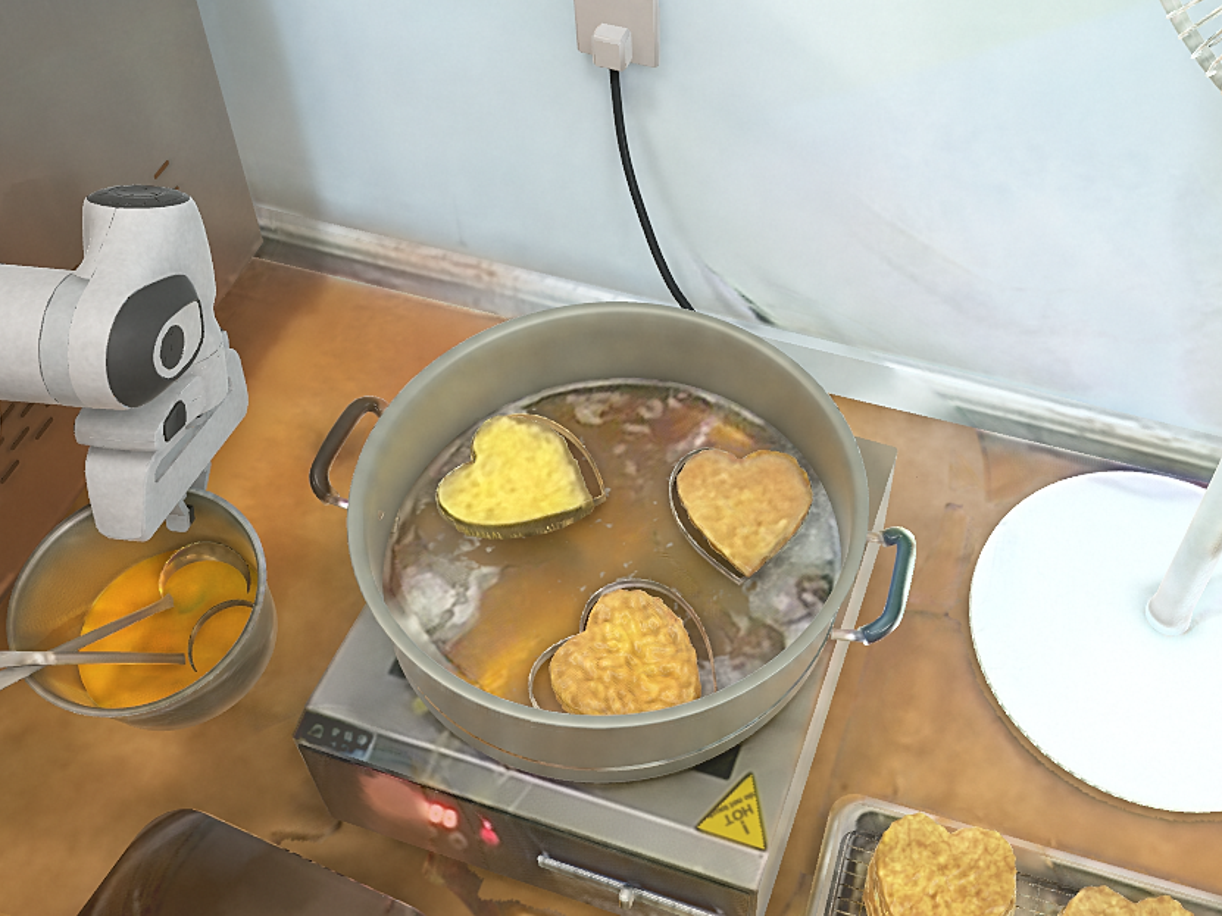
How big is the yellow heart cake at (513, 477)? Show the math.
Physical span ≈ 12.8 cm
Edges: (439, 507), (571, 455)
Span in pixels = √((571 - 439)² + (507 - 455)²) = 142 px
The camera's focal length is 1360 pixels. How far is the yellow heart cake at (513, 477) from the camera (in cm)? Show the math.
Depth = focal length · physical span / span in pixels = 1360 · 12.8 / 142 = 122.6 cm
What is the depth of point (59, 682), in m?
1.07
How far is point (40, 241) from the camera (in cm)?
116.1
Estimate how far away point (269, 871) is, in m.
1.03
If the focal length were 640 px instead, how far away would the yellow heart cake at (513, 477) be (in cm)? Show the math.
Depth = focal length · physical span / span in pixels = 640 · 12.8 / 142 = 57.7 cm
